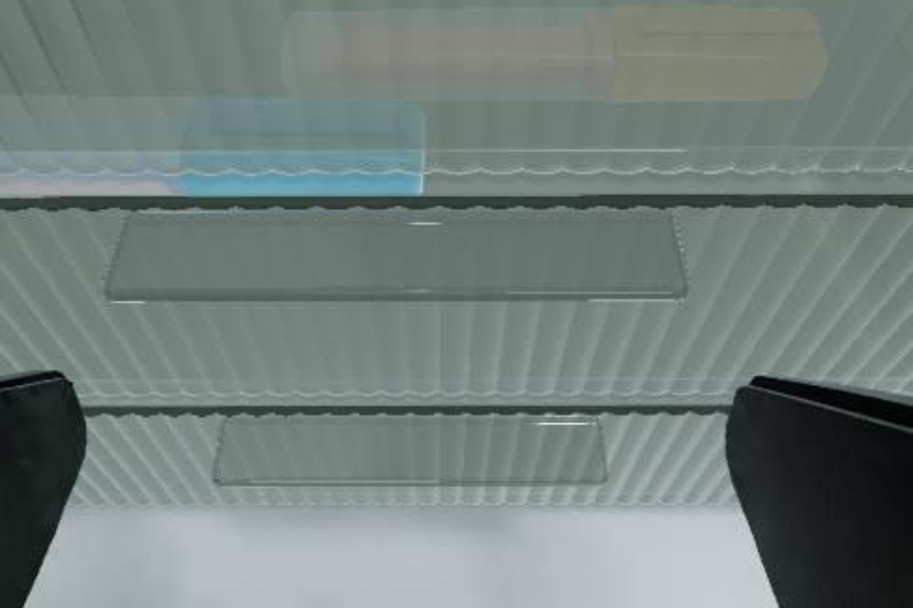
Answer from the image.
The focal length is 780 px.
Find the distance between the spot at 687,569 and the camera.
A) 8.9 cm
B) 4.7 cm
C) 17.2 cm

C

What is the Euclidean distance from the gripper fingertips to the spot at 719,549?
A) 19.1 cm
B) 33.4 cm
C) 10.9 cm
D) 6.2 cm

C

What's the approach-axis offset to the spot at 255,513 from the fingertips?
A) 1.1 cm
B) 4.7 cm
C) 2.9 cm
D) 1.7 cm

C

